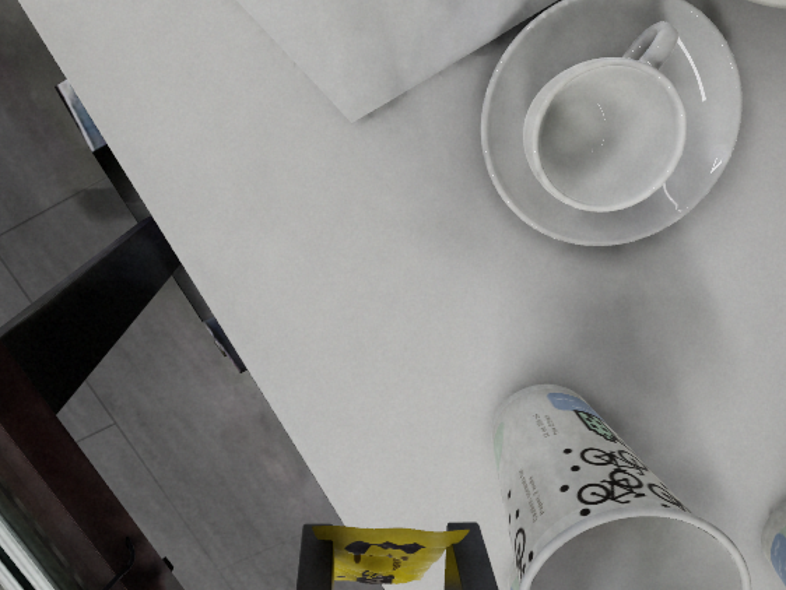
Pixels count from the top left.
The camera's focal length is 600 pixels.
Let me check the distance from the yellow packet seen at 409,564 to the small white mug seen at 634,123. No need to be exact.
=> ~0.21 metres
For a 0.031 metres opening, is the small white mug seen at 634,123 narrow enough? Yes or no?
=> No
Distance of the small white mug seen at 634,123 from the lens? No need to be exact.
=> 0.27 metres from the camera.
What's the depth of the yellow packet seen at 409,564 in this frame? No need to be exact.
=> The camera is 0.15 metres from the yellow packet seen at 409,564.
